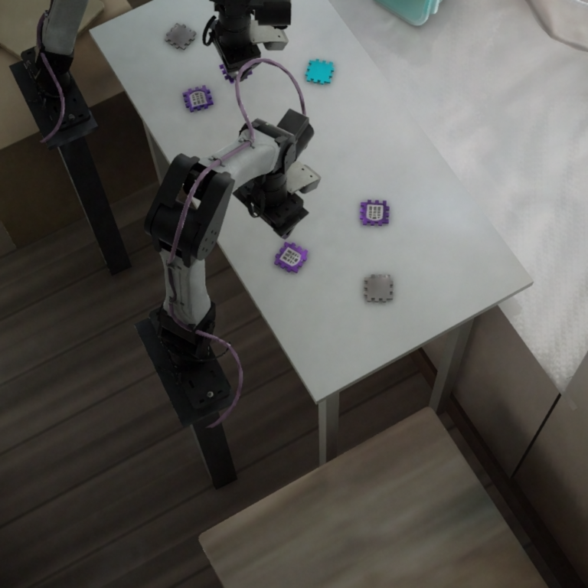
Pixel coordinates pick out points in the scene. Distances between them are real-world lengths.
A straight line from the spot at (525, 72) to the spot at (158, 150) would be 0.86 metres long.
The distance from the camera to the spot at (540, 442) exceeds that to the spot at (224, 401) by 0.33 metres.
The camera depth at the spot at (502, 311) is 2.05 metres.
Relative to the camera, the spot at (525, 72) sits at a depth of 2.26 metres.
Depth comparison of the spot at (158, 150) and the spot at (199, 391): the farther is the spot at (158, 150).
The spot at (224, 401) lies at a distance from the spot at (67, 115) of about 0.64 metres.
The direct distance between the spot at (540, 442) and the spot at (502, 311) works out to 0.34 metres.
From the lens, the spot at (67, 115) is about 2.12 metres away.
